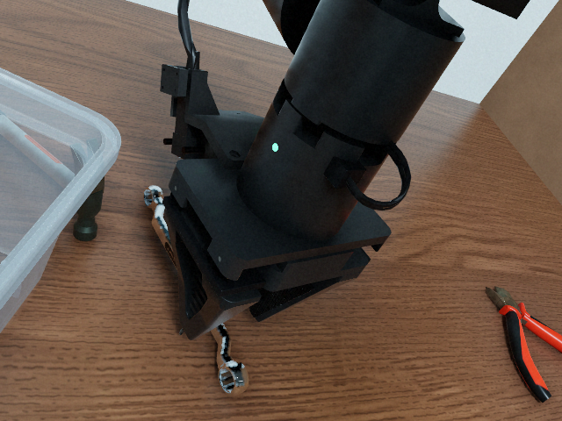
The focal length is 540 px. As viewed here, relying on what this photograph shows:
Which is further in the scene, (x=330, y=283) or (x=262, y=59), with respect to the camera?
(x=262, y=59)

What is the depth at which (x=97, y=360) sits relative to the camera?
0.967 ft

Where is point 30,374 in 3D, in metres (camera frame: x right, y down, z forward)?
(-0.127, 0.084, 0.274)

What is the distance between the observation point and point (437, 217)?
0.55 m

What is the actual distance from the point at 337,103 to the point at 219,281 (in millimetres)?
91

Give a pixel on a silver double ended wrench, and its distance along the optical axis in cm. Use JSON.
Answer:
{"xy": [230, 370], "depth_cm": 30.2}

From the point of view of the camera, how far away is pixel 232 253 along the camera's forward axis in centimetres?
22.0

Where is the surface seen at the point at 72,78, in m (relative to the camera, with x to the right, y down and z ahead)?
(-0.179, -0.114, 0.465)

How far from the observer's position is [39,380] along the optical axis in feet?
0.90

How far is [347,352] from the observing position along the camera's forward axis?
372 mm

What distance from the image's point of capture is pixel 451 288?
47.4 cm

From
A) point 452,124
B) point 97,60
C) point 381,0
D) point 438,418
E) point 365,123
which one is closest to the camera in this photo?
point 381,0

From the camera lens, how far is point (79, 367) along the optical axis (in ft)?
0.94

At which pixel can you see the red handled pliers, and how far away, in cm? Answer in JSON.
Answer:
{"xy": [542, 331], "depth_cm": 46.9}

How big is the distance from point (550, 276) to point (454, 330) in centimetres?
18.8

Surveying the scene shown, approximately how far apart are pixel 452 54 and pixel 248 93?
0.39 meters

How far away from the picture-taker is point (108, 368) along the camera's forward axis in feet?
0.96

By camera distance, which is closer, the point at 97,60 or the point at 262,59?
the point at 97,60

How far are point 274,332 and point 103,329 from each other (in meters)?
0.11
